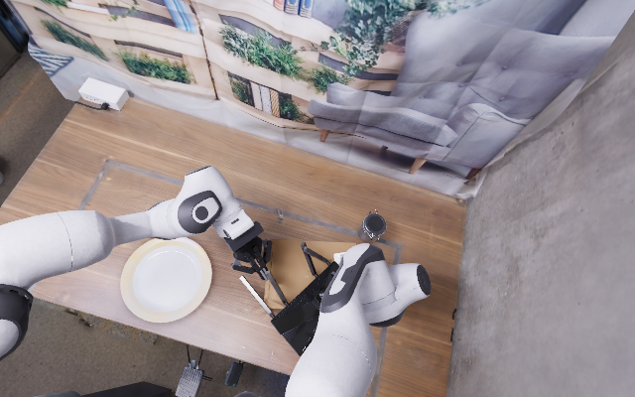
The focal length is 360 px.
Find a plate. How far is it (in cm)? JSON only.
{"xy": [147, 293], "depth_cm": 108.6}
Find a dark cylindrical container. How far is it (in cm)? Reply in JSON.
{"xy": [368, 229], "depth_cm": 116.7}
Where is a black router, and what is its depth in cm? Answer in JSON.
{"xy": [307, 308], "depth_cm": 104.2}
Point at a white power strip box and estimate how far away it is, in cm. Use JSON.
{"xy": [107, 92], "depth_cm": 128.4}
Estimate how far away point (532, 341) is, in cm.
81.6
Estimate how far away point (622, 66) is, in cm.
82.1
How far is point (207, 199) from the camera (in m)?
0.829
